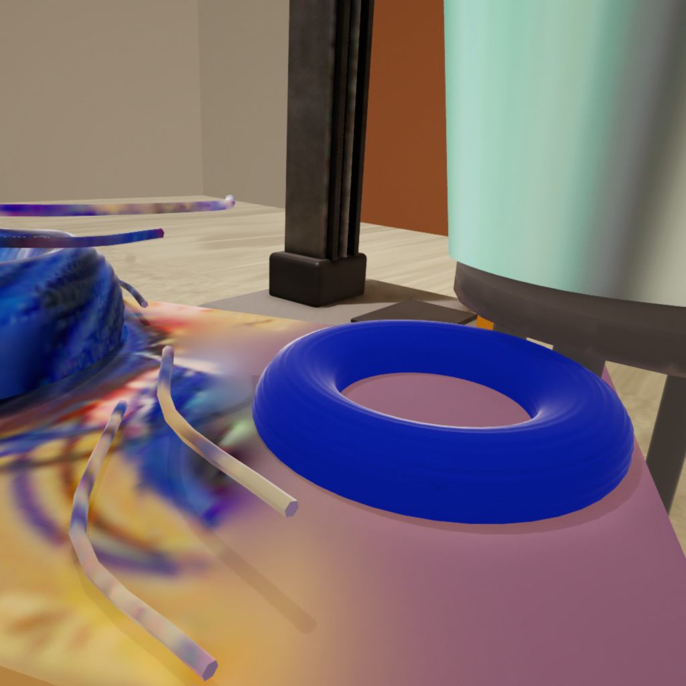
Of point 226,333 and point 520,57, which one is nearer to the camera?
point 520,57

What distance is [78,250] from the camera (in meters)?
0.343

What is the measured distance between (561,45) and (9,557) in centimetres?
35.9

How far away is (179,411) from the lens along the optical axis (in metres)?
0.292

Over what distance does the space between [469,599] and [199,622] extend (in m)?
0.085

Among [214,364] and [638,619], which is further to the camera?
[214,364]

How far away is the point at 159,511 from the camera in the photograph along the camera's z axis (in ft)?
0.698

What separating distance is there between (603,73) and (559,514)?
0.236 metres

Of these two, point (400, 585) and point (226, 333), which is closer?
point (400, 585)

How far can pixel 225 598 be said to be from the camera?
17.4cm

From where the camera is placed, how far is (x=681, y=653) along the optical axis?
0.164 meters

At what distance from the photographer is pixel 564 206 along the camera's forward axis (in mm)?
336

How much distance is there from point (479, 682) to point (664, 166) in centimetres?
28.1

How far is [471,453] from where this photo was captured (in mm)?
218

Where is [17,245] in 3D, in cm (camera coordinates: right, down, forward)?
(-15.3, -4.6, 25.9)

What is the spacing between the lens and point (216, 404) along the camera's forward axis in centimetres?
30.1

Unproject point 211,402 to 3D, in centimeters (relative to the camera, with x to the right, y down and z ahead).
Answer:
(-7.2, 3.3, 30.3)

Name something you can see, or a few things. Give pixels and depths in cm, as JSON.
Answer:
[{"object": "blue cable coil", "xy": [84, 299], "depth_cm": 32.7}]
